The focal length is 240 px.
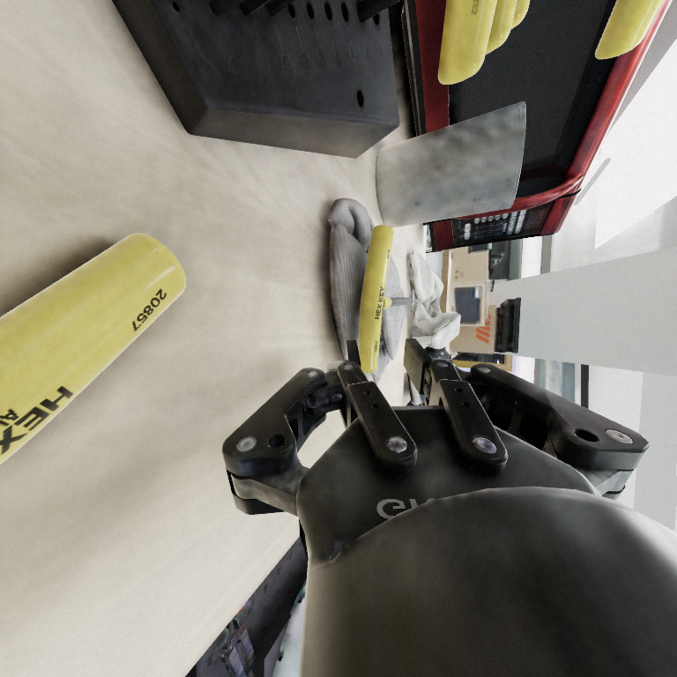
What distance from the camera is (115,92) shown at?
8.0 centimetres

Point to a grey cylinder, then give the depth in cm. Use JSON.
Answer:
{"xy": [409, 187], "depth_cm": 29.0}

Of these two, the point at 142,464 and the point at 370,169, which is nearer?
the point at 142,464

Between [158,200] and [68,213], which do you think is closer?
[68,213]

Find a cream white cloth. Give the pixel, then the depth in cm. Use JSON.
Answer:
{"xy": [425, 280], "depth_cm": 51.9}

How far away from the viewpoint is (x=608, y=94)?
0.314m

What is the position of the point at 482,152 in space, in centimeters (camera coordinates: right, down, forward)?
(15.1, -19.4, 24.9)

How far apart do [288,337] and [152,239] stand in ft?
0.319

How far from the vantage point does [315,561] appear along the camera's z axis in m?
0.050

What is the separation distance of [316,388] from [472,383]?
0.249 feet

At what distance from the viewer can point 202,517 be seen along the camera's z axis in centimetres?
11.4

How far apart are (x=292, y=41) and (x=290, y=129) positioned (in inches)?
1.29

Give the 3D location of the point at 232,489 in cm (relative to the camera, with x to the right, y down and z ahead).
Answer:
(-3.7, 5.2, 8.2)

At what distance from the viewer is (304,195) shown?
17.4 cm

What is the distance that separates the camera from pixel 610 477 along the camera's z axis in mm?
73

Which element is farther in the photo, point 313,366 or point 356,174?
point 356,174

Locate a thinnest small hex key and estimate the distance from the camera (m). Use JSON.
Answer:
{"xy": [457, 40], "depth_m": 0.076}

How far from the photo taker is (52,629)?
0.238ft

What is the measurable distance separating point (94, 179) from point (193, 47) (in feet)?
0.200

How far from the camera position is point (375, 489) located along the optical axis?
64 millimetres
